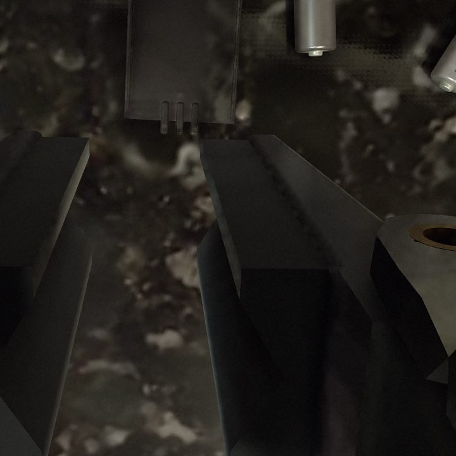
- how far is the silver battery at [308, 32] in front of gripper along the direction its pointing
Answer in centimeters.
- Roughly 7.1 centimeters
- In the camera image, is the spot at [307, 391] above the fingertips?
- No
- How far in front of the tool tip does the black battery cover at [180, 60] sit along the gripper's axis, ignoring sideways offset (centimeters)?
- Roughly 7.8 centimeters
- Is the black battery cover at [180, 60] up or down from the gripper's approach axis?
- Up
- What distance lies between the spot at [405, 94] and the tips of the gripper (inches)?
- Roughly 4.1 inches
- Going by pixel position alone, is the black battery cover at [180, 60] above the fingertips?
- Yes
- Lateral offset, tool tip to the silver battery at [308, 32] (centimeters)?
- Right 4.0 centimeters
